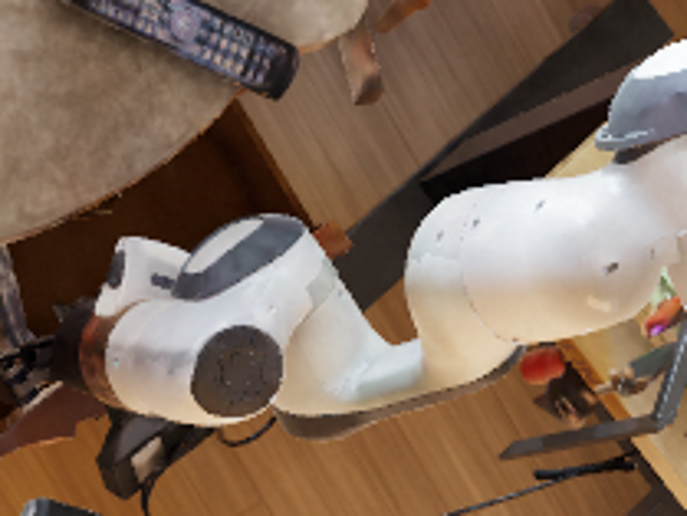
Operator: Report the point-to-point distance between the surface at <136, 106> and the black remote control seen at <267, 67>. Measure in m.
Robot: Looks like 0.1 m.
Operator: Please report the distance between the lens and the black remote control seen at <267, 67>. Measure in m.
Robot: 2.2 m from the camera.
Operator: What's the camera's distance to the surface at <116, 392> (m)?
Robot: Approximately 2.0 m.
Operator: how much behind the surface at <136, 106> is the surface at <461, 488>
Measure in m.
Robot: Approximately 0.7 m.
